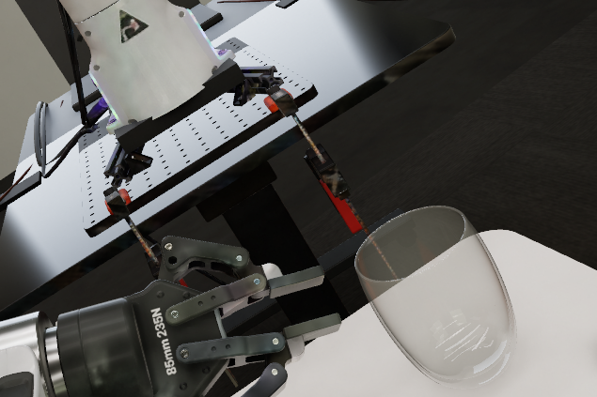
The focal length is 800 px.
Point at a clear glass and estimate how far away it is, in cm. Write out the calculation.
Pixel: (412, 283)
Edges: (396, 216), (487, 383)
Span in pixels = sqrt((487 - 396)^2 + (383 - 216)^2) = 190 px
Actual span ≈ 12.8 cm
Depth = focal length * actual span / span in pixels = 800 * 12.8 / 190 = 53.9 cm
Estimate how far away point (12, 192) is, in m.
1.25
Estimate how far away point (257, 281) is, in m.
0.52
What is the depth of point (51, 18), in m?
1.75
